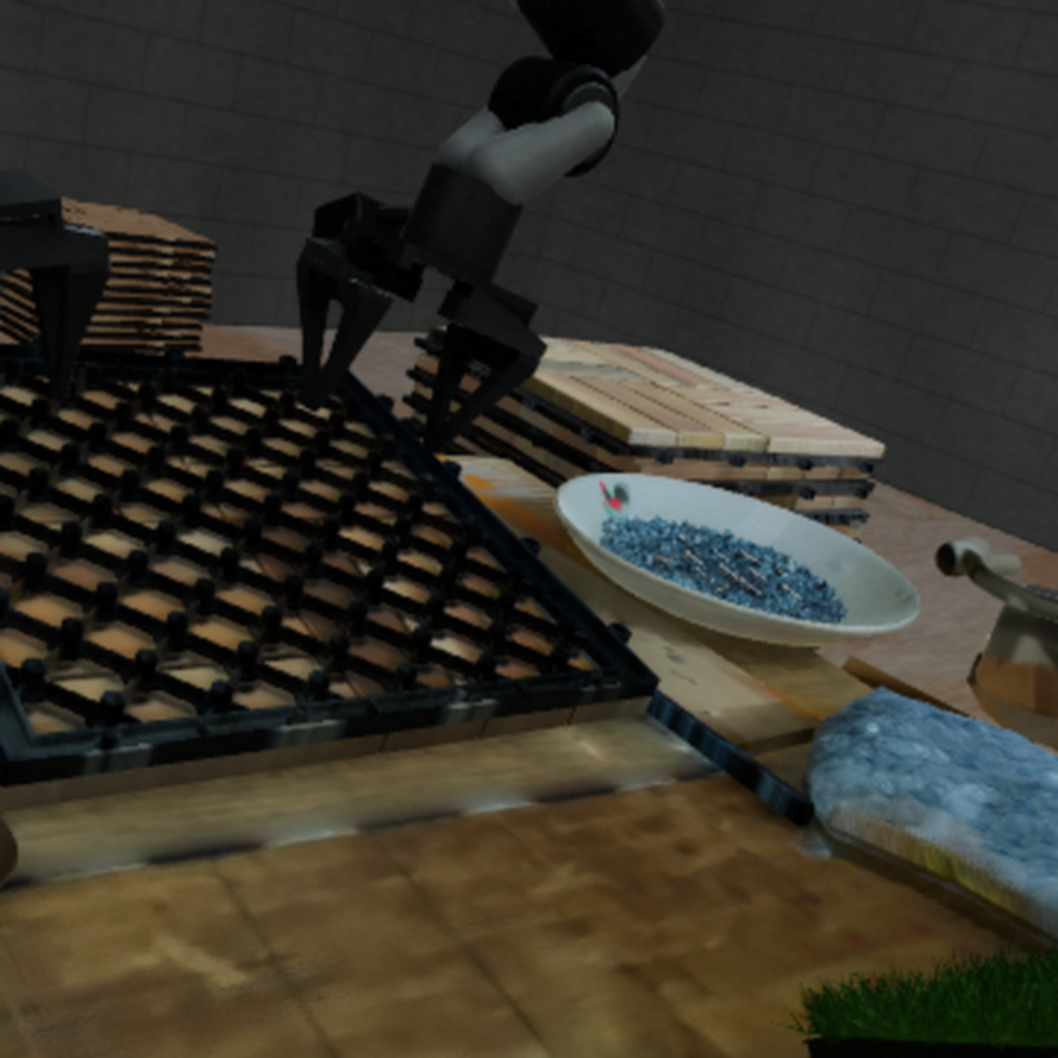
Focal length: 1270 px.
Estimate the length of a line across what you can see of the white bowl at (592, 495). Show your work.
Physical size ≈ 21.4 cm
Edges: (552, 504), (910, 623)
Apparent size = √((910 - 552)² + (623 - 504)²) = 377 px
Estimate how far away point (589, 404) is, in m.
0.997
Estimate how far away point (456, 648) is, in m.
0.585
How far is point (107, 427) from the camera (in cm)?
62.8
